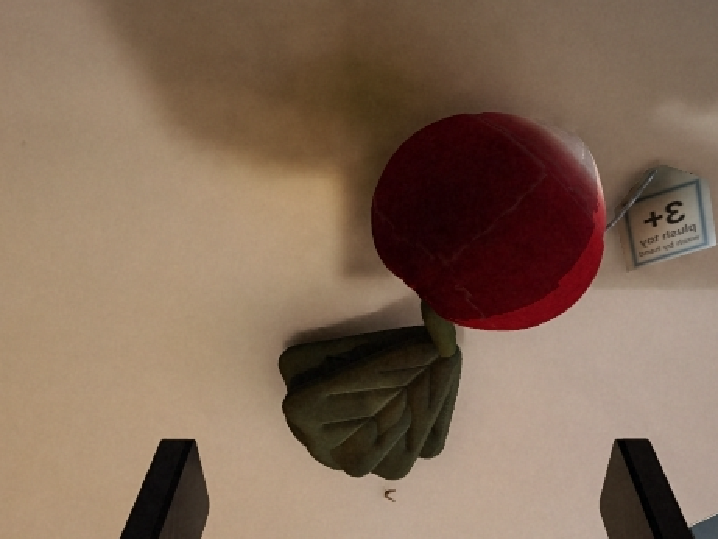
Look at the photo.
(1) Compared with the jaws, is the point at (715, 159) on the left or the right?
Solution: right
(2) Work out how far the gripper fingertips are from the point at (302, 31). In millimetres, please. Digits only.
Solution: 149
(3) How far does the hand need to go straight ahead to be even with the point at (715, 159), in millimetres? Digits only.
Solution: 127
